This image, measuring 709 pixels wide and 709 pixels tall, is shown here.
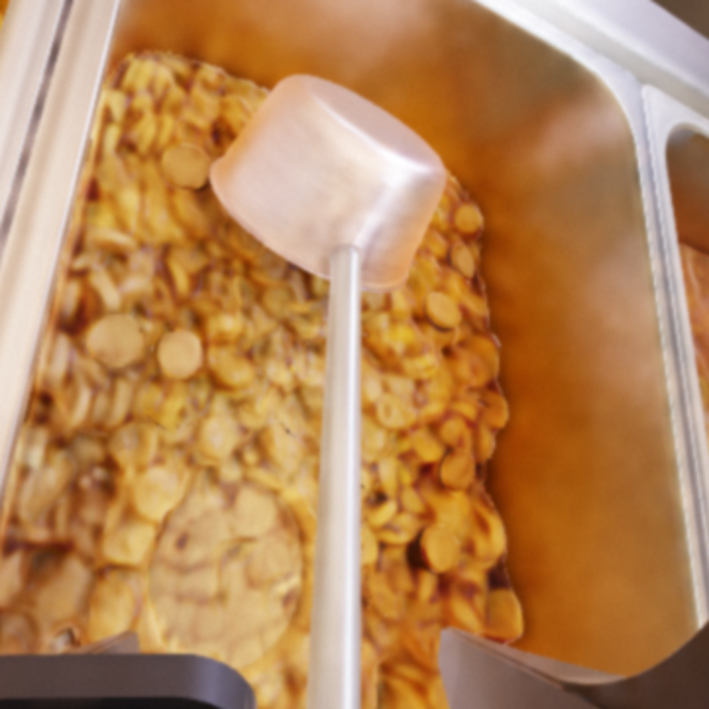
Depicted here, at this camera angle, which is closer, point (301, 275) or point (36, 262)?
point (36, 262)

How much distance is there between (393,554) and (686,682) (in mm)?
320

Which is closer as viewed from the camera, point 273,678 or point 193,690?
point 193,690

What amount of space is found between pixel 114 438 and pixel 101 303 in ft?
0.225

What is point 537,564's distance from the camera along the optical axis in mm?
376

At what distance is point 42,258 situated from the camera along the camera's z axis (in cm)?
17.3

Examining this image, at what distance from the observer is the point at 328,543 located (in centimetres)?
22.2

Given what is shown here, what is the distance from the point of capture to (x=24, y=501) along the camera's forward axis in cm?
26.1

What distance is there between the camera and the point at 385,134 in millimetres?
294

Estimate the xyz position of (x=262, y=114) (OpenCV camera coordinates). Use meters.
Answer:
(-0.049, -0.120, 0.288)

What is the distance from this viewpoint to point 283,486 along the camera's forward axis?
13.95 inches

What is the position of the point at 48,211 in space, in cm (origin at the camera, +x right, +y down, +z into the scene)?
(-9.7, -4.6, 17.7)

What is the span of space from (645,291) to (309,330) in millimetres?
192

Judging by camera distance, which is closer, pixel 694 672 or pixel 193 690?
pixel 193 690

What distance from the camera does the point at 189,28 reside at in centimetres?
34.1

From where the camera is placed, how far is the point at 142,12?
31.3 centimetres

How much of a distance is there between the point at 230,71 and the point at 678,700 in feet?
1.296
